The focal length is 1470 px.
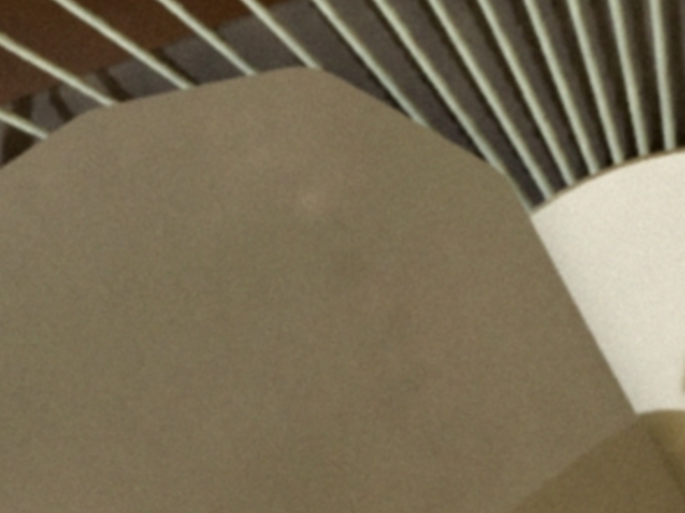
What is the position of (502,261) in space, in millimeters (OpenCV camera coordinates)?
(18, 1, 167)

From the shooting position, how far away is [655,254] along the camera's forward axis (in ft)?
0.55

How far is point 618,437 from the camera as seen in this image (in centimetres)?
16.2

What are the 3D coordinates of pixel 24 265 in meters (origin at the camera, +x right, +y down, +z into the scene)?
(-0.034, 0.001, 0.157)

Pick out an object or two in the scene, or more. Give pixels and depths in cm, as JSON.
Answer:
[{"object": "fan blade", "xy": [282, 302], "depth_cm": 15.8}]

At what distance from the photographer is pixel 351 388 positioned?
0.15m

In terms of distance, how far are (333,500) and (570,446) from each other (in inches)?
1.11

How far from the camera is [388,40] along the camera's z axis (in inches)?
7.31

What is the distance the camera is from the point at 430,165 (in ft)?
0.55

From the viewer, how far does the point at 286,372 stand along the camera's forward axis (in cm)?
15.5

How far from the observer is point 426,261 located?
0.537 ft

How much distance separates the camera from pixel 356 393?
0.510ft
